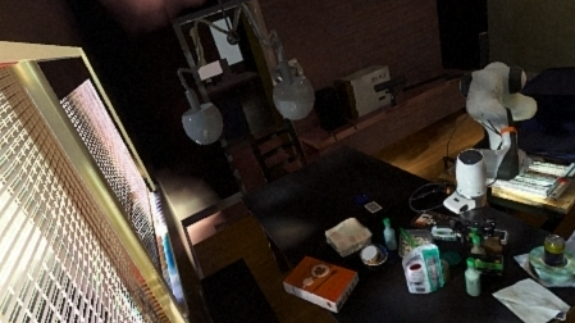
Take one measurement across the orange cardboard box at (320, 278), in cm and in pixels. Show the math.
True size ~ 20.2 cm
Opposite edges: (311, 302), (328, 262)
Size in the image = sqrt((328 - 311)**2 + (302 - 262)**2) = 43 px
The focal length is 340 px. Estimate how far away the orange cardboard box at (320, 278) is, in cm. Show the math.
Distance = focal length * true size / size in the image = 340 * 20.2 / 43 = 159.7 cm
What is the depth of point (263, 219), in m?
2.201
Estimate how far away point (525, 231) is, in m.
1.484
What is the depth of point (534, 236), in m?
1.447
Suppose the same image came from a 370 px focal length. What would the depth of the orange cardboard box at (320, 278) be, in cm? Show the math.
Distance = focal length * true size / size in the image = 370 * 20.2 / 43 = 173.8 cm
